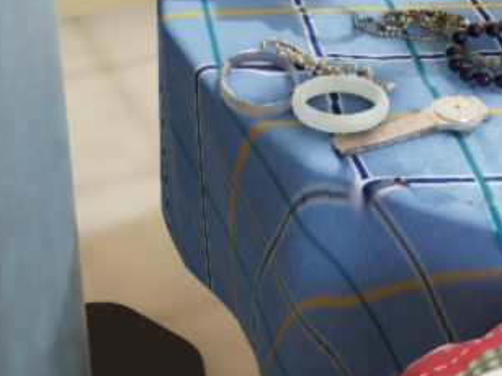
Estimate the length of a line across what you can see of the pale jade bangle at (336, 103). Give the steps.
True size ≈ 7.2 cm
Edges: (292, 103), (389, 103)
Size in pixels = 389 - 292 = 97 px
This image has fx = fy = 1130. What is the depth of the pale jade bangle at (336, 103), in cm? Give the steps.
Distance = focal length * true size / size in pixels = 1130 * 7.2 / 97 = 83.9 cm
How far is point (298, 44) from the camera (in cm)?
93.6
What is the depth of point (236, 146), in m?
0.88
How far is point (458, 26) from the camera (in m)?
0.96
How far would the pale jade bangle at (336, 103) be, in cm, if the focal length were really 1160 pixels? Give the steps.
Distance = focal length * true size / size in pixels = 1160 * 7.2 / 97 = 86.1 cm
